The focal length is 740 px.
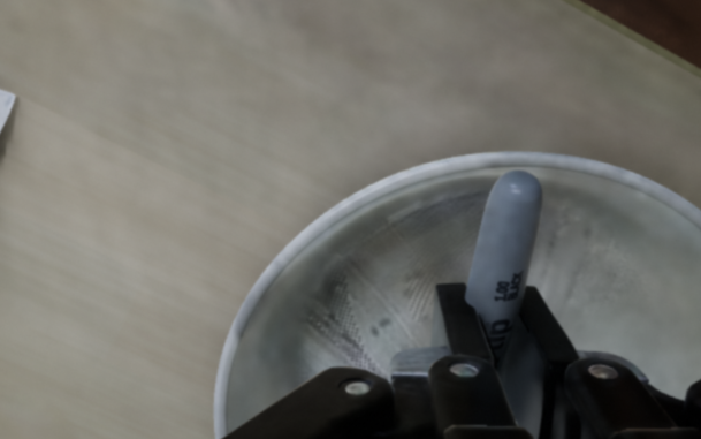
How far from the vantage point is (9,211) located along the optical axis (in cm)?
22.3

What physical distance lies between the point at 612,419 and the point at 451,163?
7.0 cm

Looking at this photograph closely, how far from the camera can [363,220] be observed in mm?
196

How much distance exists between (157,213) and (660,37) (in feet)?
3.395

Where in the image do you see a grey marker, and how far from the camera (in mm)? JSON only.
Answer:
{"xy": [501, 297], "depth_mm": 145}

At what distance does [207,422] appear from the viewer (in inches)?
9.68

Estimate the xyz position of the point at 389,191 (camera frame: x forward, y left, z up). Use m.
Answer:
(0.165, -0.009, 0.006)

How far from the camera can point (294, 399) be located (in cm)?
11.2

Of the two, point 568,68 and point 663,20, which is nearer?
point 568,68

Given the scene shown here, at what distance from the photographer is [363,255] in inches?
8.17

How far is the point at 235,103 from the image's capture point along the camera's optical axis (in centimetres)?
21.2

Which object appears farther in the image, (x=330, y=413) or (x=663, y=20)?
(x=663, y=20)

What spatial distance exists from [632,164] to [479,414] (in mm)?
133

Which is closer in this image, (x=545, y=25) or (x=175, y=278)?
(x=545, y=25)

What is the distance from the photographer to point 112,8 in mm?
204

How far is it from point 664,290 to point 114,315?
165 mm

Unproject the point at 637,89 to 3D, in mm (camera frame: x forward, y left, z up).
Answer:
(211, -82, 37)

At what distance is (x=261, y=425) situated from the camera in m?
0.106
